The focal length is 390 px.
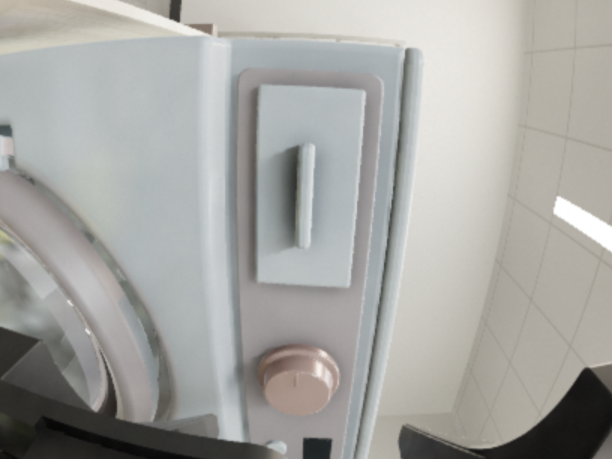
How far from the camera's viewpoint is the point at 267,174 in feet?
0.601

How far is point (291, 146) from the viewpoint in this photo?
0.583 feet

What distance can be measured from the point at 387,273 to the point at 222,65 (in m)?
0.134

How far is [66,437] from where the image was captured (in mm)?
35

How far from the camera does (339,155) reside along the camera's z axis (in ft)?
0.584

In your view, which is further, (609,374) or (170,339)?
(170,339)

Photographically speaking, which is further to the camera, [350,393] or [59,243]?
[350,393]

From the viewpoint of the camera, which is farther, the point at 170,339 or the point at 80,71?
the point at 170,339

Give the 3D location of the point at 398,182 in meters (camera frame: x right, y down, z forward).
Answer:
(0.045, -0.023, 0.187)

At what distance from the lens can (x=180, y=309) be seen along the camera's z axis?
202mm

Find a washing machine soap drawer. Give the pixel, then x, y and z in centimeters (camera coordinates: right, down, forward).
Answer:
(323, 218), at (0.8, -0.5, 19.0)

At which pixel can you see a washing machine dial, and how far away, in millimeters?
(284, 381), 211 millimeters

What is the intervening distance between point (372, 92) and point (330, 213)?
0.061 m

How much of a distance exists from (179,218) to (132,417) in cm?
13.3

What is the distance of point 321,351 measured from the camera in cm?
22.1

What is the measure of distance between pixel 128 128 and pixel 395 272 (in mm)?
153

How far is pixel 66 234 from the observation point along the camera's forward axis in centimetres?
18.0

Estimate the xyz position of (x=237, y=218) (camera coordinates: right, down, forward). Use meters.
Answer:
(-0.035, -0.005, 0.197)

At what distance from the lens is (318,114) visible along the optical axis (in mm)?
172
